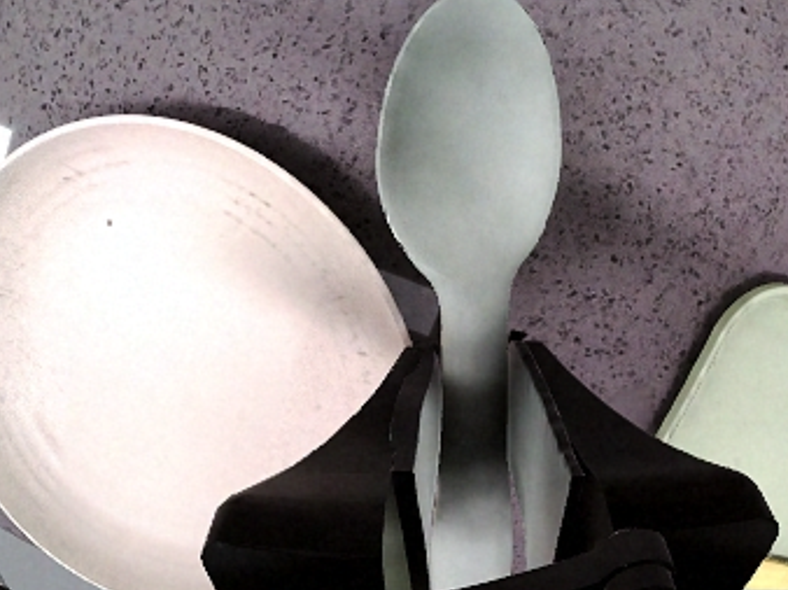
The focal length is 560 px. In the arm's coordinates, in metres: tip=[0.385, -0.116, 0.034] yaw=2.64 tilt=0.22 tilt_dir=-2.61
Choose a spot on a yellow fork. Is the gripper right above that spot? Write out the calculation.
Yellow fork: pixel (786, 577)
Where the gripper would land: (440, 304)
Gap right in the picture ≈ 0.193 m
Gap up in the picture ≈ -0.171 m
Picture right, in the arm's axes = (cos(yaw), sin(yaw)) = (cos(2.64), sin(2.64)) = (-0.877, 0.481)
Picture up, in the arm's axes = (-sin(yaw), cos(yaw)) = (-0.481, -0.877)
Move = gap right · picture right + gap up · picture up = 0.193 · (-0.877, 0.481) + (-0.171) · (-0.481, -0.877) = (-0.087, 0.243) m
Target = tip + move = (0.385, -0.116) + (-0.087, 0.243) = (0.298, 0.127) m
Length of the move = √((-0.087)² + 0.243²) = 0.258 m
Lined up (within 0.02 m)? 0.258 ≥ 0.02, so no
